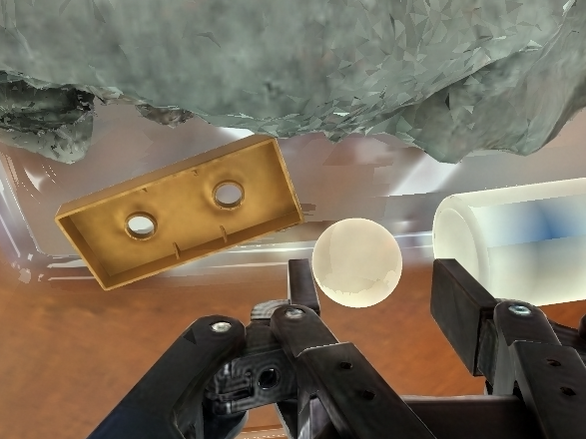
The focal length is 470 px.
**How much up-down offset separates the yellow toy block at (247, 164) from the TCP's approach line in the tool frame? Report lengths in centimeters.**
4 cm up

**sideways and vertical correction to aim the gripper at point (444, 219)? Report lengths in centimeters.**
4 cm right and 1 cm up

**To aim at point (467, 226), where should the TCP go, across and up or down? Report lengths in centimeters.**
4 cm right and 2 cm up

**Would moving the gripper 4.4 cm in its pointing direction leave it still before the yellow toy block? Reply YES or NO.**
NO

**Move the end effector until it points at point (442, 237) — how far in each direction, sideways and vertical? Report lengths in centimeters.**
4 cm right and 1 cm up

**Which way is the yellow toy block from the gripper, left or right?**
left

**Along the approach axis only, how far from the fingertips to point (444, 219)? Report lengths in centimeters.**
~3 cm

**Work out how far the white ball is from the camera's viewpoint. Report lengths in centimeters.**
~17 cm

